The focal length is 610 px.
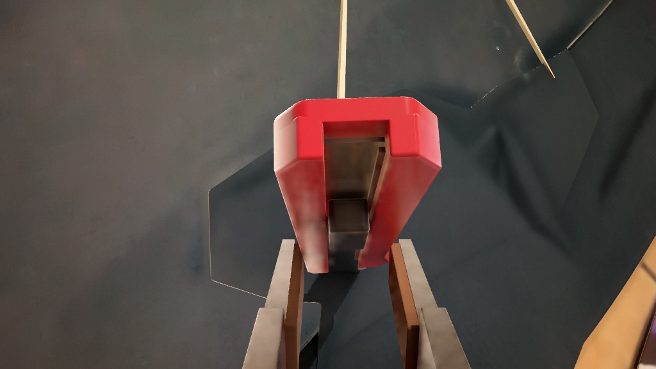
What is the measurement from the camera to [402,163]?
10.0 centimetres

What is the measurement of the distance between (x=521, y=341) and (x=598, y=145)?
0.502ft

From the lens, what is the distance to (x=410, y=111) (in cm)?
9.9

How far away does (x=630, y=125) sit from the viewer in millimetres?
391

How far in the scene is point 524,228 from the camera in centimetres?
32.0

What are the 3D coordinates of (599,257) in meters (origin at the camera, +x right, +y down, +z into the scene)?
(0.152, 0.041, 0.341)

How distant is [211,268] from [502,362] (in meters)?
0.134

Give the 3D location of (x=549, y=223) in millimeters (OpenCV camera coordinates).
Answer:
(120, 21, 331)

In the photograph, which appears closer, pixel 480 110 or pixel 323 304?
pixel 323 304

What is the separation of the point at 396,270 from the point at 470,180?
13.9cm

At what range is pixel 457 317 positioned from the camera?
27.4 cm

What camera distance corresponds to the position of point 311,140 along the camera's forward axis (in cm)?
9.7

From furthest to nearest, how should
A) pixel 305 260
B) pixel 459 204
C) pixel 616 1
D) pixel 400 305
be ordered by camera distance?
pixel 616 1 > pixel 459 204 > pixel 305 260 > pixel 400 305

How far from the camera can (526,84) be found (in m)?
0.345

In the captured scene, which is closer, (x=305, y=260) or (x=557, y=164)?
(x=305, y=260)

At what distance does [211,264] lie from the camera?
0.229m

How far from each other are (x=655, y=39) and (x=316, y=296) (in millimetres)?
332
